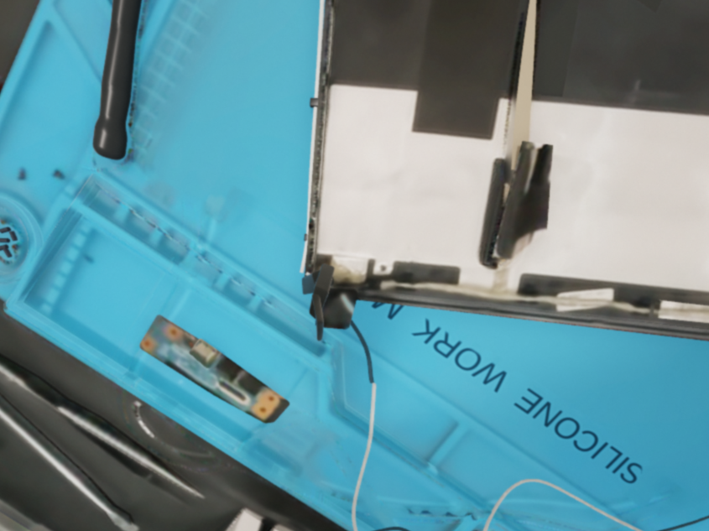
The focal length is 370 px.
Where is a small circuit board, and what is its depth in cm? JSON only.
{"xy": [248, 400], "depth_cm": 19.1}
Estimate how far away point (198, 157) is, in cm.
17.2
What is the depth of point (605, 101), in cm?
15.6
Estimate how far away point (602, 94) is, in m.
0.16
